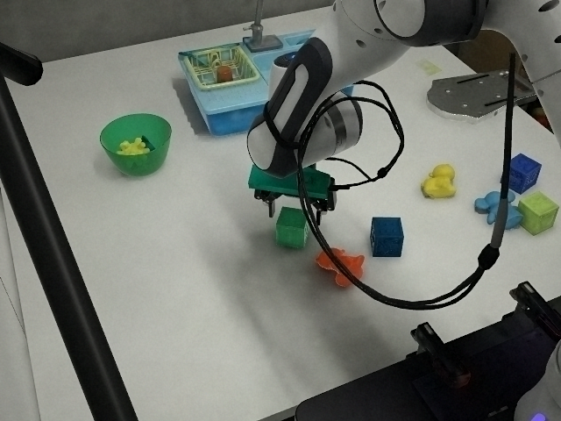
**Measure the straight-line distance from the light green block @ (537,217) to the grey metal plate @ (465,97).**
Approximately 1.5 feet

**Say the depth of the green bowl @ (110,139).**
Approximately 4.8 feet

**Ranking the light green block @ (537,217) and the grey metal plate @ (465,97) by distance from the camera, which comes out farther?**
The grey metal plate

